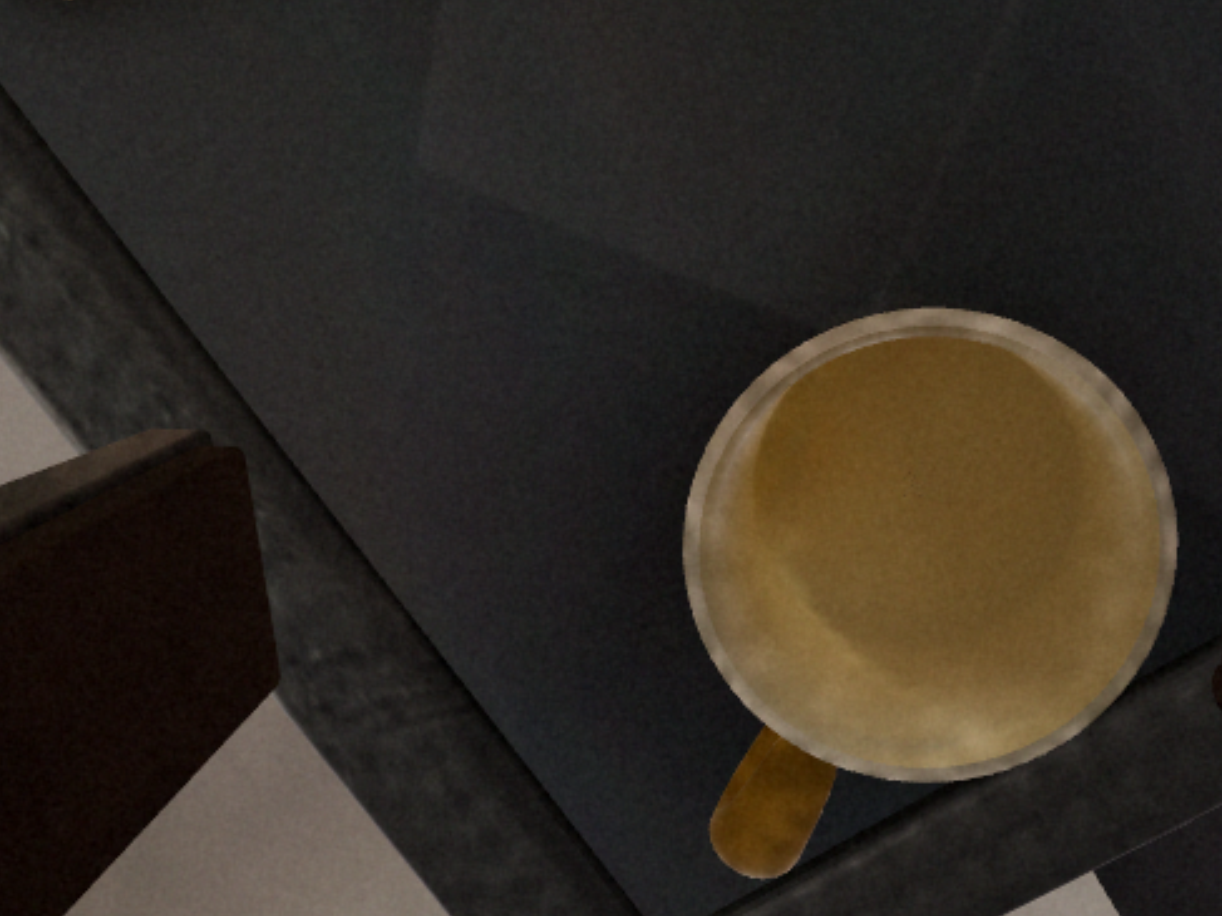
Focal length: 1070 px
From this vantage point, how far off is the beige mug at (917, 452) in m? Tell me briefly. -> About 0.270 m from the camera.
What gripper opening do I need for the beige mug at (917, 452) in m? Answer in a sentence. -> I'd say 0.092 m.
